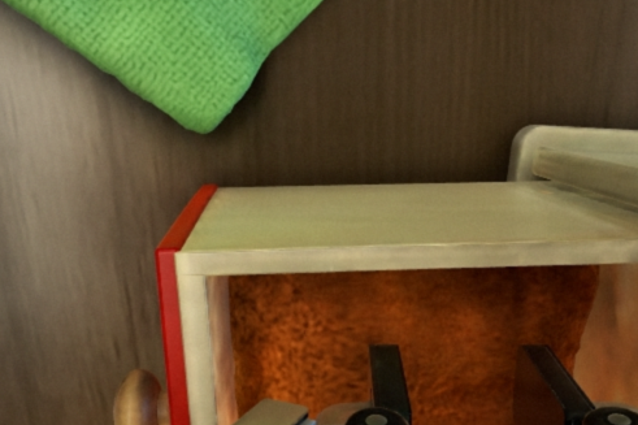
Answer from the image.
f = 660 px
Query: Pixel (321,186), relative to the gripper: left side or right side?
Result: Left
Query: How should I move — left/right, up/down — so the gripper aims at pixel (66,381)? No need to be exact.
Result: Left by 12cm, down by 3cm
Query: Along the approach vector, what's the offset from the TCP to pixel (66,381)? No need to be exact.
Result: About 5cm
Query: vertical offset, wrist-cam image, gripper line to pixel (321,186)
No need to be exact.
Result: Up by 4cm
Query: How much approach distance remains between the fingertips and pixel (321,186)? No need to be exact.
Result: About 6cm
